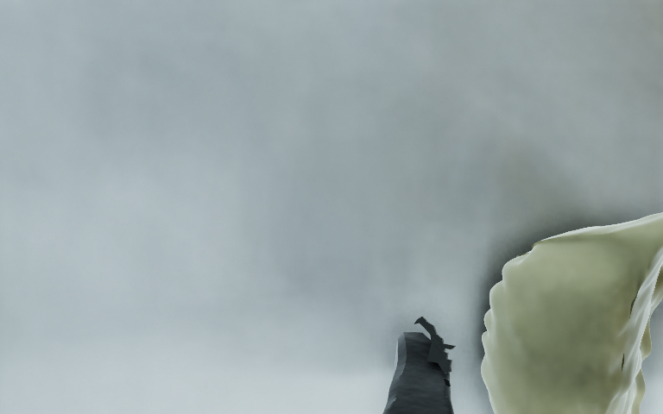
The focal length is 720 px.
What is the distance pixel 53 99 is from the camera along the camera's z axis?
122mm

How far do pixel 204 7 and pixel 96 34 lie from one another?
0.73 inches

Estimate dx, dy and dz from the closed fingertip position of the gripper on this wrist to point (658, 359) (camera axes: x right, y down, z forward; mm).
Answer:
(16, 0, 13)

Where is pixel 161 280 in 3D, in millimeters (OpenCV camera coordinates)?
(-30, 13, 128)

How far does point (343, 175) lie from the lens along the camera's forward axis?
124mm

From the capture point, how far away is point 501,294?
0.376 ft

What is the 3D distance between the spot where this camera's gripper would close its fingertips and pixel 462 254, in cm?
2.9

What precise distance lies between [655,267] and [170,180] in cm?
7.8

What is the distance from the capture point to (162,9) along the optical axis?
119mm

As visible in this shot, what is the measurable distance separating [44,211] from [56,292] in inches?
0.58

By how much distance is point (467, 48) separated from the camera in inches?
4.73

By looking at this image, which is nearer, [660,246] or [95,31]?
[660,246]

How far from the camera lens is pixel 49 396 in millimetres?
132

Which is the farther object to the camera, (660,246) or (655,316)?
(655,316)

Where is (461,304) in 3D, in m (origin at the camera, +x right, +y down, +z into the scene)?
(0.023, 0.017, 0.128)

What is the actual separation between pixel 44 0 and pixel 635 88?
99mm

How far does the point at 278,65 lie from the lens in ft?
0.40

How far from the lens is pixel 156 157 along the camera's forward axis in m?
0.12

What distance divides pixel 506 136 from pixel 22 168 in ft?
0.27

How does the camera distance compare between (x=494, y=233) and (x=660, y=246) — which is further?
(x=494, y=233)

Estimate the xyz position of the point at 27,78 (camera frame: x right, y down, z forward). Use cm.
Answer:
(-5.1, -2.2, 12.2)

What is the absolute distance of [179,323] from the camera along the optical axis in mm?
129

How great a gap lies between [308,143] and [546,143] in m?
0.04
